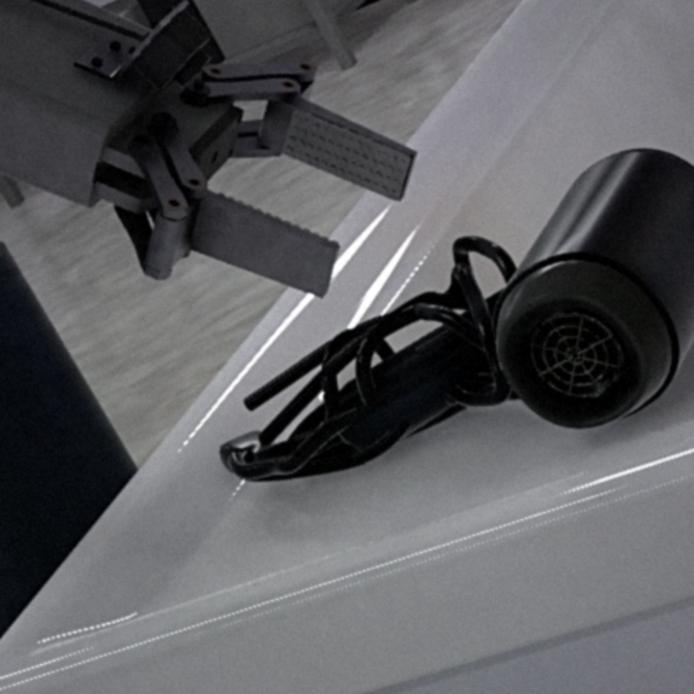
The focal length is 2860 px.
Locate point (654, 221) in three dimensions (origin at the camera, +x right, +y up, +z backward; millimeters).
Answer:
(118, 48, -1098)

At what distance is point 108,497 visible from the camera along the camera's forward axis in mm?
1904

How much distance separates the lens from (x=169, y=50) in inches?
45.14

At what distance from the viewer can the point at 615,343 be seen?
1064 millimetres

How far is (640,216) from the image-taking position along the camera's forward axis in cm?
109.7

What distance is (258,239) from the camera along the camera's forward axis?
112.5cm

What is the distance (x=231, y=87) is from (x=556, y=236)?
0.177 m

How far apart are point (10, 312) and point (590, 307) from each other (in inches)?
34.34

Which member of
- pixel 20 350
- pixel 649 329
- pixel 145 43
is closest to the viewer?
pixel 649 329

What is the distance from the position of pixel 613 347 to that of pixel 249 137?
0.724 ft

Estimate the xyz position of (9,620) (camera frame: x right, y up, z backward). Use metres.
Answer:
(-0.224, -0.182, -1.903)

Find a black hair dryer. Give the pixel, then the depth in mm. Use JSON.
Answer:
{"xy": [640, 317], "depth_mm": 1058}

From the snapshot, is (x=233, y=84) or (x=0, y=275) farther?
(x=0, y=275)

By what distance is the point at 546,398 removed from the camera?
3.556 ft

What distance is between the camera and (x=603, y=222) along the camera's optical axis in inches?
42.87

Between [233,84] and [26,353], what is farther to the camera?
[26,353]

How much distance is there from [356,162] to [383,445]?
120mm

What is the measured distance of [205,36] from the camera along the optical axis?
115.9 cm
